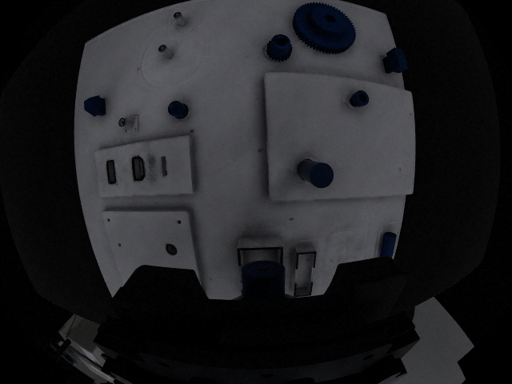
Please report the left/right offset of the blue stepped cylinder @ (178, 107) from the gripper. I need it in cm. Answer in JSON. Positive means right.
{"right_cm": -7.0}
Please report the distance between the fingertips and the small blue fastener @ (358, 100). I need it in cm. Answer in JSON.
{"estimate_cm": 17.6}
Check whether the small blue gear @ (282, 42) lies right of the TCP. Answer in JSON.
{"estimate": true}
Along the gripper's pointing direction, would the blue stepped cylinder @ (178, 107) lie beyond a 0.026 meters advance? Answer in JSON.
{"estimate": true}
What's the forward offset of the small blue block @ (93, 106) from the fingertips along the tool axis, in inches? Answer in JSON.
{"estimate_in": 1.6}
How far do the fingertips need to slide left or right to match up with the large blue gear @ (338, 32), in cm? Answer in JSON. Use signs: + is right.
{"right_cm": 6.8}
